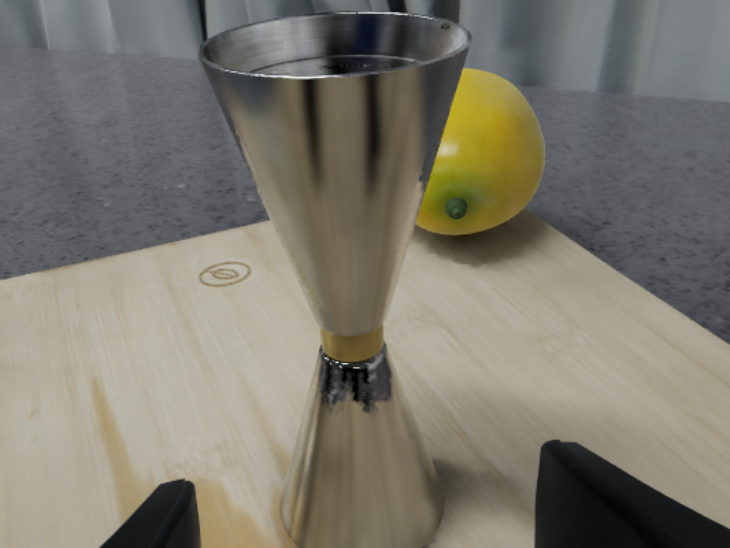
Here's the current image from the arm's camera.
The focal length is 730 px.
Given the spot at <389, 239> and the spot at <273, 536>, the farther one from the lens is the spot at <273, 536>.
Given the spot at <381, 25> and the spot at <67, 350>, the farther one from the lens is the spot at <67, 350>.
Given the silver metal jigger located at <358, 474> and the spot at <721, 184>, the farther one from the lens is the spot at <721, 184>.
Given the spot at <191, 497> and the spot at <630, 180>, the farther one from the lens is the spot at <630, 180>.
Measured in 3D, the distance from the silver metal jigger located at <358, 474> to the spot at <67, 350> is 131 mm.
